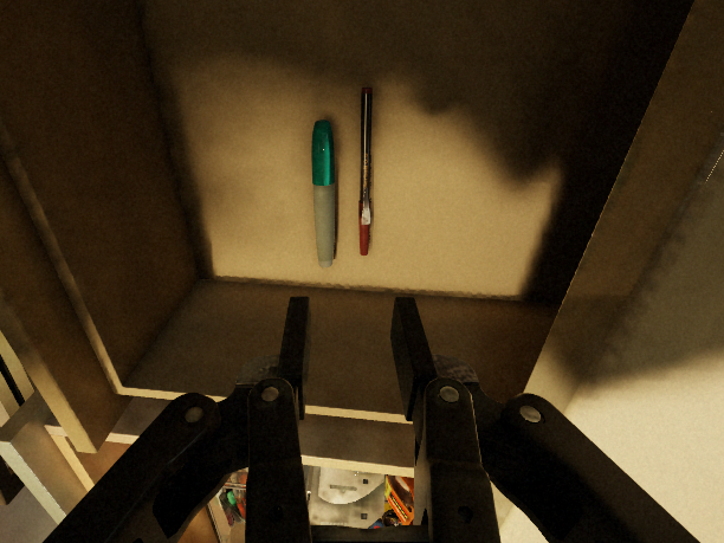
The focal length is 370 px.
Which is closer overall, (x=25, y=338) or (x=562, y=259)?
(x=25, y=338)

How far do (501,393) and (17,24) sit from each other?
1.242ft

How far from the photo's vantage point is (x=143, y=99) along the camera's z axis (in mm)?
278

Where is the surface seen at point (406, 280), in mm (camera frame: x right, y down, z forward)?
(44, 9, 392)

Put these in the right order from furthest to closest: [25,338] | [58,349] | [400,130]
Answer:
1. [400,130]
2. [58,349]
3. [25,338]

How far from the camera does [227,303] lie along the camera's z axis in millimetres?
369

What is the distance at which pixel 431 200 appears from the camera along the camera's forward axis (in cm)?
34.2

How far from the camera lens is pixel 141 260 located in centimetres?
29.1

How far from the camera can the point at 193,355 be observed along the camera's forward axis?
12.19 inches

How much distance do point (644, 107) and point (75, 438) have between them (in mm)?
488

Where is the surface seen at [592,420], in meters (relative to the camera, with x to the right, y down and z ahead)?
(0.093, 0.060, 0.162)

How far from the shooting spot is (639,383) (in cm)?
14.9

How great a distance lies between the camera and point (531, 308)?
0.392m

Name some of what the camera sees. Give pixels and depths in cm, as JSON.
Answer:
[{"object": "pen", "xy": [366, 161], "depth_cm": 31.3}, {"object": "marker", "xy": [325, 172], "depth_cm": 30.8}, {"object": "translucent plastic packaging", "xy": [344, 490], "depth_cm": 44.2}]

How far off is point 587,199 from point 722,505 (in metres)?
0.226

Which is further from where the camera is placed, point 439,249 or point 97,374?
point 439,249

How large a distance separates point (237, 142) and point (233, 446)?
285 mm

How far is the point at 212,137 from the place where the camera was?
0.314 m
